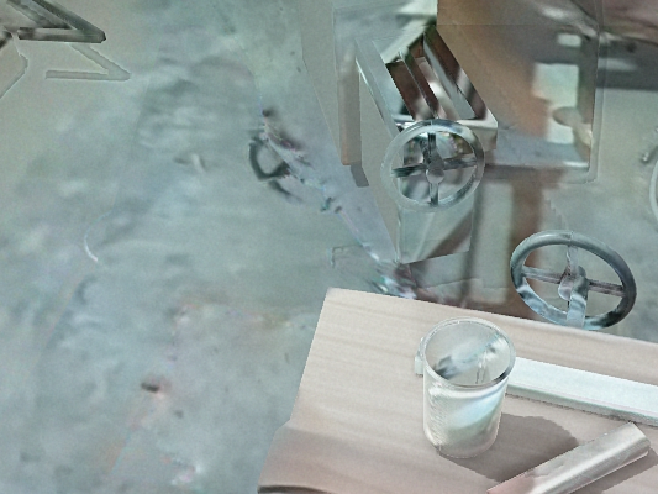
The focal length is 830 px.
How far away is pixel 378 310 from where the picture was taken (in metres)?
1.254

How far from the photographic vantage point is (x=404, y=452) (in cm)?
106.9

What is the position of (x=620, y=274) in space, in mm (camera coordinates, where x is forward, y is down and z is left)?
(1243, 42, -436)

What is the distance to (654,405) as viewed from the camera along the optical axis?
3.479 ft

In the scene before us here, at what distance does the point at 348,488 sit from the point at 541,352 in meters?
0.346

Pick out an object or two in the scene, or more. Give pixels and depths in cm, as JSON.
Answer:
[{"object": "short bar", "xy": [606, 451], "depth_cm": 101.8}, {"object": "clear jar", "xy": [480, 376], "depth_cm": 106.8}, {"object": "long pale slat", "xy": [583, 395], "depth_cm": 108.0}]

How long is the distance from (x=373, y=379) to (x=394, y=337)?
83 mm

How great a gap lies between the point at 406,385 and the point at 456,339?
0.149 m

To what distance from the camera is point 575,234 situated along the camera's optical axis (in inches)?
48.38

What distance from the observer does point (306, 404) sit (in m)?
1.134

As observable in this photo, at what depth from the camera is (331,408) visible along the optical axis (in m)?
1.127

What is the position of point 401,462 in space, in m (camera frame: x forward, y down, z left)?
(1.059, 0.276, -0.093)

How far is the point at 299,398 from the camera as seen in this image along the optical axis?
114.2 centimetres

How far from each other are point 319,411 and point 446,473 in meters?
0.190

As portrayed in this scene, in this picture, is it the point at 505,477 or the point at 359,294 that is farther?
the point at 359,294

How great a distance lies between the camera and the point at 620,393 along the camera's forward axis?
42.41 inches

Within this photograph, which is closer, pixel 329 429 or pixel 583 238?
pixel 329 429

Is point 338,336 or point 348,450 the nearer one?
point 348,450
